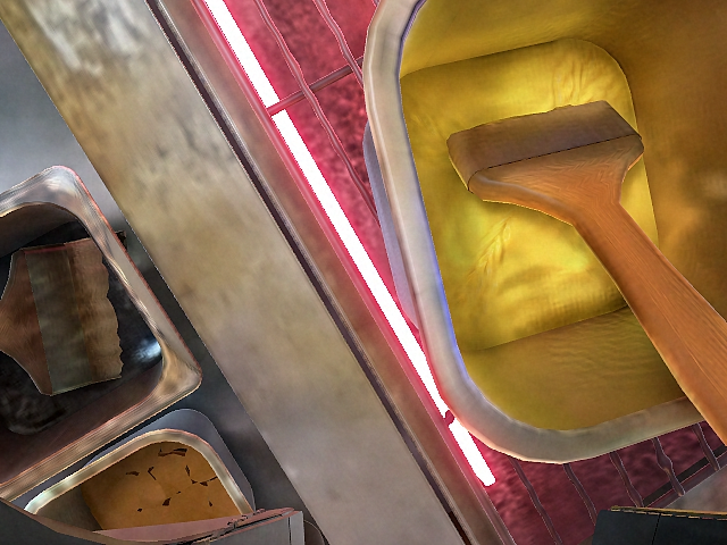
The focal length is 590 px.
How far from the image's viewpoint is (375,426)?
0.283 m

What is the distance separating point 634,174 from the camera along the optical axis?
22.9 cm

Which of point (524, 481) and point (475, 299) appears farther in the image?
point (524, 481)

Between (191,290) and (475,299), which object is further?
(191,290)

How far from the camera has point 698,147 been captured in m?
0.204

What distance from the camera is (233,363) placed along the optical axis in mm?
291

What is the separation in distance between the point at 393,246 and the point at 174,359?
21.1 centimetres

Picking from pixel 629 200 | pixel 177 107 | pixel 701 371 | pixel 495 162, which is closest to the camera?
pixel 701 371

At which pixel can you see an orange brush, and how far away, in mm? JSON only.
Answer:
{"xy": [578, 157], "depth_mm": 203}

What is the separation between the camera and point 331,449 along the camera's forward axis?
0.292m

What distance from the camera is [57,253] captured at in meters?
0.404

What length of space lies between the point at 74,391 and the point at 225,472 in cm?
14.3

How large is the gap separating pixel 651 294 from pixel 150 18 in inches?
8.84

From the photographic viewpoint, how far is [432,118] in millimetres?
214

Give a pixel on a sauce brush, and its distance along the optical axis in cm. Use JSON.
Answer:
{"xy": [66, 346], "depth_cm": 40.5}

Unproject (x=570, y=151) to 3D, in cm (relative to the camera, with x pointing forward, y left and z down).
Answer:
(20.5, -7.2, -4.2)

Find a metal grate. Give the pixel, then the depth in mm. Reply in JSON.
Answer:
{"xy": [303, 93], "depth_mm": 240}

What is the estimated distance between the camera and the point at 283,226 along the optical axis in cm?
33.1

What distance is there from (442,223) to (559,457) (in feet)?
0.316

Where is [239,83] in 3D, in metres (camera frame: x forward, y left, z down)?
(0.235, 0.050, -0.076)
